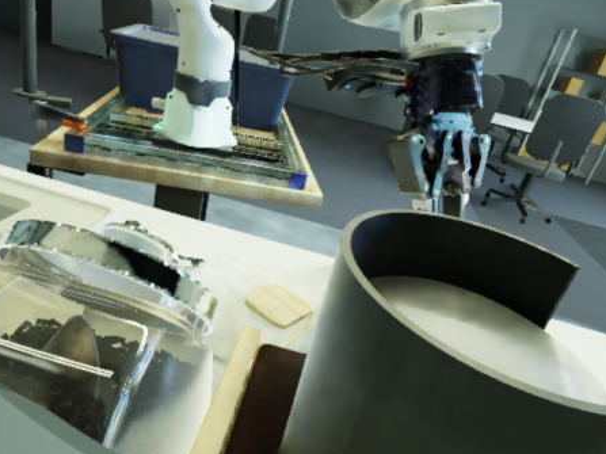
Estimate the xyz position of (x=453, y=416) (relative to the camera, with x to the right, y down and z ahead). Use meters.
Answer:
(0.023, 0.029, 0.069)

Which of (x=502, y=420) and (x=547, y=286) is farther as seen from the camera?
(x=547, y=286)

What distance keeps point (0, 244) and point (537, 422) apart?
0.239 meters

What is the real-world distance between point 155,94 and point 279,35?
41.2 centimetres

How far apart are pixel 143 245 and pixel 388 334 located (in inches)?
8.66

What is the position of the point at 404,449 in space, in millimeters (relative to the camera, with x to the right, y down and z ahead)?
(17, 37, 76)

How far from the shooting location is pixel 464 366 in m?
0.066

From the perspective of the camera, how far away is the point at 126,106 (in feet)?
4.072

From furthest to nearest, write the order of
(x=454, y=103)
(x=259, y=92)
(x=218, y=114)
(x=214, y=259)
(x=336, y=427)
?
(x=259, y=92) → (x=218, y=114) → (x=214, y=259) → (x=454, y=103) → (x=336, y=427)

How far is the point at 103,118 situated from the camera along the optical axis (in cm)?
101.5

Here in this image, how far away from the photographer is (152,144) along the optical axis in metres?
0.928

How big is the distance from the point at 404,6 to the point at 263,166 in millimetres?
569

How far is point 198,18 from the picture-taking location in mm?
836

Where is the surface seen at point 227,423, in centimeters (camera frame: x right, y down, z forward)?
(-2.3, 6.1, 13.7)

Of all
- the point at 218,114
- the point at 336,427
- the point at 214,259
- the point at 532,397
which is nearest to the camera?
the point at 532,397

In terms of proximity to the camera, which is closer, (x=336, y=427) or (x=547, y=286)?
(x=336, y=427)

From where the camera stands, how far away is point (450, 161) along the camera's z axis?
460mm

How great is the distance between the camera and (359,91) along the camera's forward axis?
0.486 metres

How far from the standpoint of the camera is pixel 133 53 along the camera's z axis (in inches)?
47.36

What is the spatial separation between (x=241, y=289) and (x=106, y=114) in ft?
2.380

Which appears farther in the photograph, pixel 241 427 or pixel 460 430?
pixel 241 427

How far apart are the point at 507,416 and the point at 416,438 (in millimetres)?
15

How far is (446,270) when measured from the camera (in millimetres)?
129
